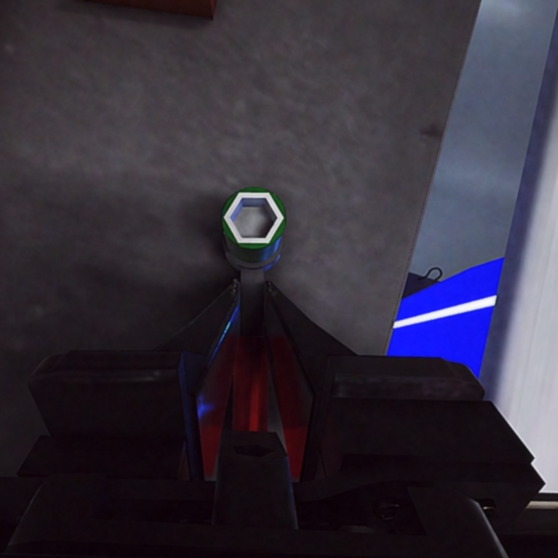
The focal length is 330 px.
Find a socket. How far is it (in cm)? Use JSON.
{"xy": [246, 225], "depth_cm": 11.9}
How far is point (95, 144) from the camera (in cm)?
15.7
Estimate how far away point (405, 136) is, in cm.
15.4
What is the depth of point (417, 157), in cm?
15.3
